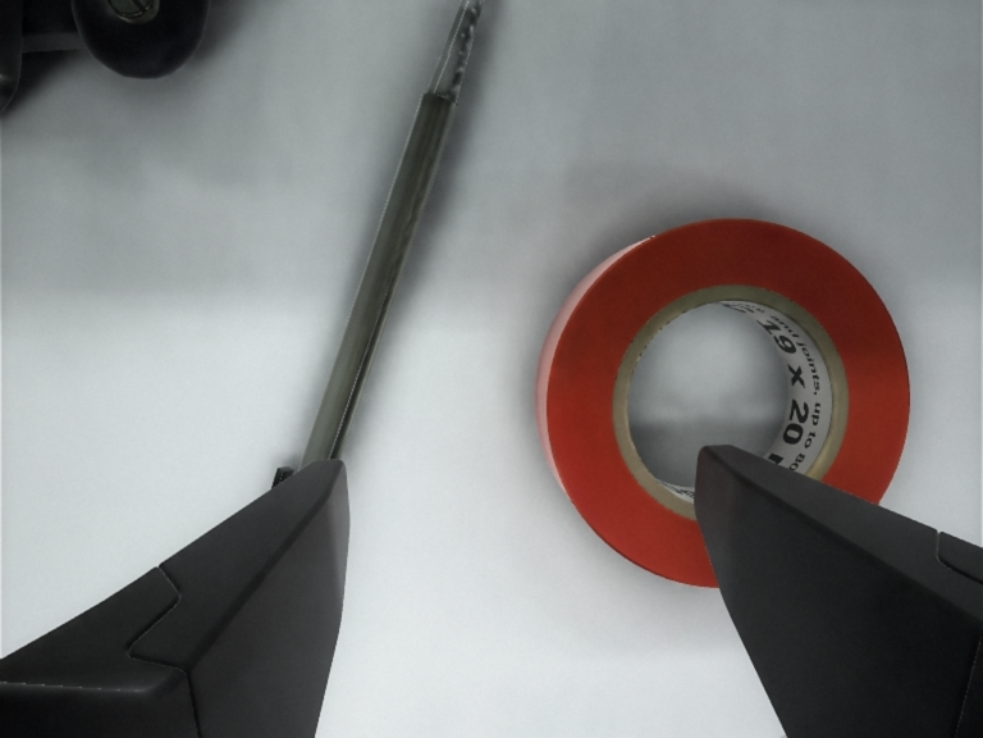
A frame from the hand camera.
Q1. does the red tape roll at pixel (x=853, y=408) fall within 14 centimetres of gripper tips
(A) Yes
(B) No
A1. (A) Yes

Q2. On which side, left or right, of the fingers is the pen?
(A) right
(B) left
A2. (B) left

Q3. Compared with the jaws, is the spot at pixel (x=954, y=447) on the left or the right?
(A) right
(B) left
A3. (A) right

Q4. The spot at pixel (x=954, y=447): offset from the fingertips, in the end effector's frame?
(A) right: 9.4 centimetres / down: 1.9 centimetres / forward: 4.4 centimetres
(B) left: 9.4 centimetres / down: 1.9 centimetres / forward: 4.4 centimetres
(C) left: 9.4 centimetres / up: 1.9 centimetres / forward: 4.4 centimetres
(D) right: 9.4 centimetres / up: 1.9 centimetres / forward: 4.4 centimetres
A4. (A) right: 9.4 centimetres / down: 1.9 centimetres / forward: 4.4 centimetres

